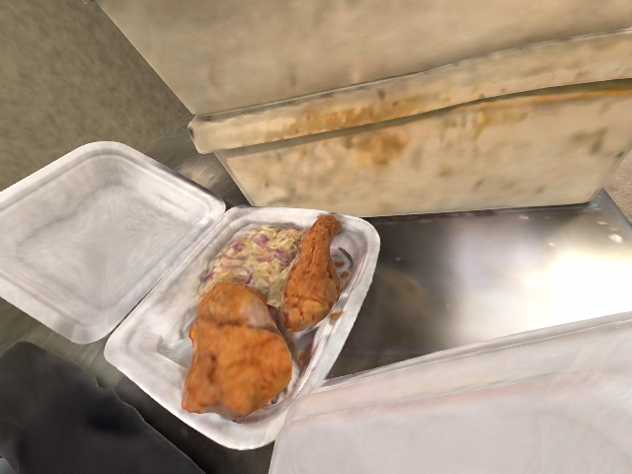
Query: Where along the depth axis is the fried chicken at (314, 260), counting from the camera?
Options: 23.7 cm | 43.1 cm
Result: 23.7 cm
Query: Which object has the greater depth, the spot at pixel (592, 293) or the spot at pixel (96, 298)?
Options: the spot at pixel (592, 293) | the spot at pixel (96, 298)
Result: the spot at pixel (96, 298)
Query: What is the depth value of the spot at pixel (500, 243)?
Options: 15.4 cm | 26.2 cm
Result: 26.2 cm
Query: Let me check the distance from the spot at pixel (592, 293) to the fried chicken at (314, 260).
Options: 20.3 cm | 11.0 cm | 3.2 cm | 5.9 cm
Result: 20.3 cm
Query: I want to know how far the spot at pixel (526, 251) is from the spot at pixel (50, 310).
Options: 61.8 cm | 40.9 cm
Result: 40.9 cm
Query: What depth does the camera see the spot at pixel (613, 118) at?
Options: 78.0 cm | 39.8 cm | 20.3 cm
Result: 20.3 cm
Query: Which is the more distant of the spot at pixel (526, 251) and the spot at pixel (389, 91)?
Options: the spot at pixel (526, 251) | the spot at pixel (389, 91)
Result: the spot at pixel (526, 251)
